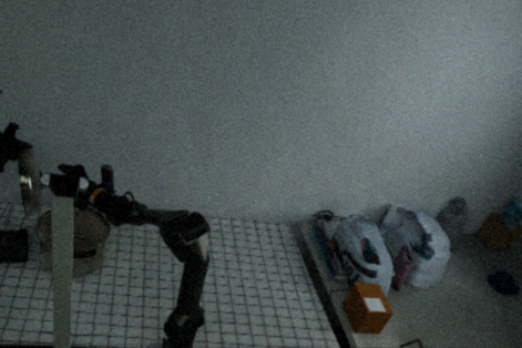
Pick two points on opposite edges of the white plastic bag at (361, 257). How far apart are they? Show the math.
Real size: about 15.4 cm
Opposite edges: (343, 262), (387, 251)
Apparent size = sqrt((387 - 343)^2 + (262 - 251)^2) = 45 px
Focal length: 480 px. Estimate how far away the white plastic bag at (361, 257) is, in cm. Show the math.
Distance = focal length * real size / apparent size = 480 * 15.4 / 45 = 164.3 cm
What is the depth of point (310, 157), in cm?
173.4
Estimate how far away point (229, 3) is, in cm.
135.1
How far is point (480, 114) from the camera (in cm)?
169.4
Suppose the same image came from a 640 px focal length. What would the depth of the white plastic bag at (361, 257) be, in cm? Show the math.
Distance = focal length * real size / apparent size = 640 * 15.4 / 45 = 219.0 cm
